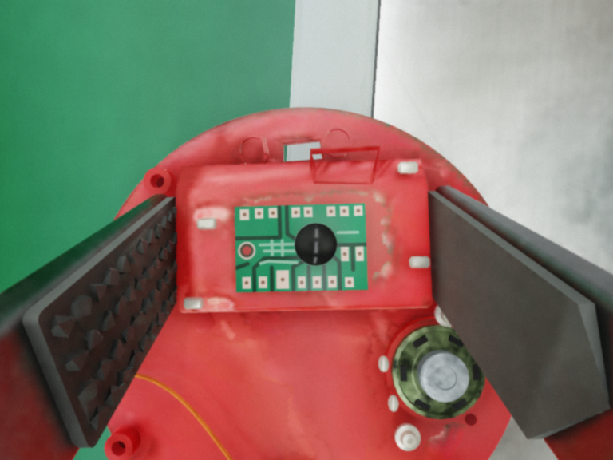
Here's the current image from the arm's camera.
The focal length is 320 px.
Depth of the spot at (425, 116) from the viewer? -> 151 millimeters or so.
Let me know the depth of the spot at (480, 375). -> 89 millimeters or so.
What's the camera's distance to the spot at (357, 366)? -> It's roughly 93 millimeters from the lens.
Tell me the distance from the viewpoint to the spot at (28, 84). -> Roughly 161 millimeters.
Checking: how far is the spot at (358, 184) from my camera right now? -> 82 millimeters from the camera.
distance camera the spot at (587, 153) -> That's 149 millimeters.
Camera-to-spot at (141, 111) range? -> Close to 159 millimeters.
